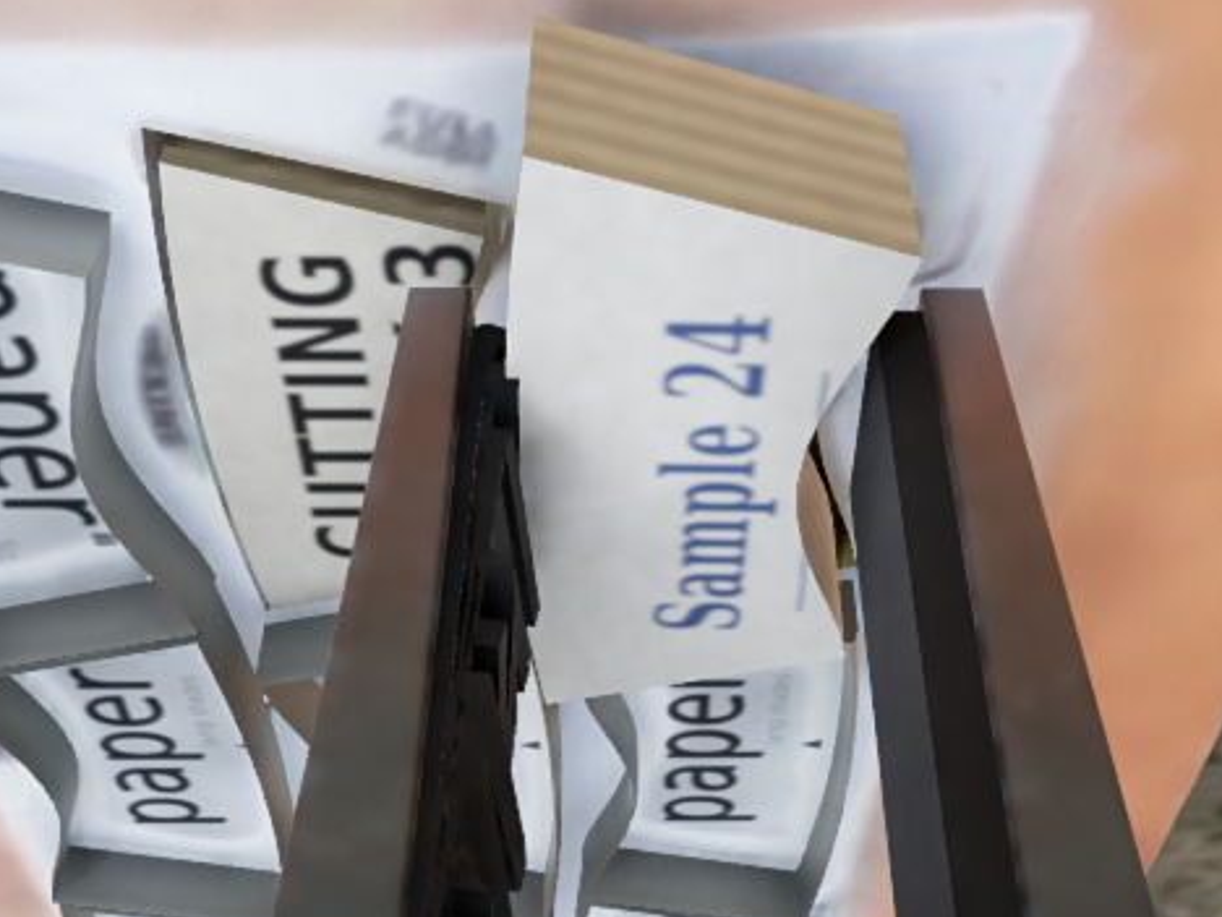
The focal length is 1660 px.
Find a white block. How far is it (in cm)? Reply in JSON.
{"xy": [648, 377], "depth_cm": 9.8}
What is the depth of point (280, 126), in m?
0.111
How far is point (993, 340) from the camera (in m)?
0.100
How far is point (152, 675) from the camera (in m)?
0.158
